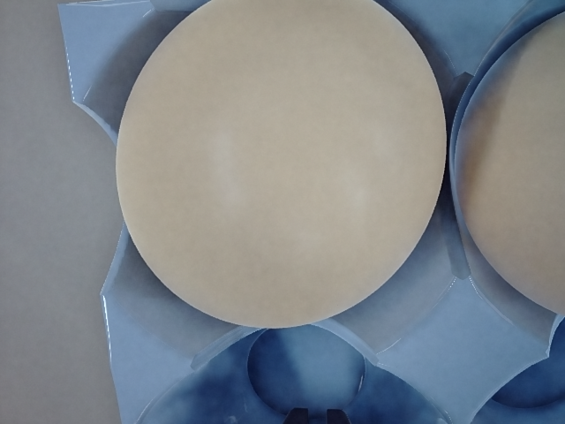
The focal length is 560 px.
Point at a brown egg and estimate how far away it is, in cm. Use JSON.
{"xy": [220, 164], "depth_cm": 5.2}
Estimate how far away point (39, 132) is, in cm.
10.2
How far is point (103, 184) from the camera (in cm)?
10.6
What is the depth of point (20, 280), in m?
0.111
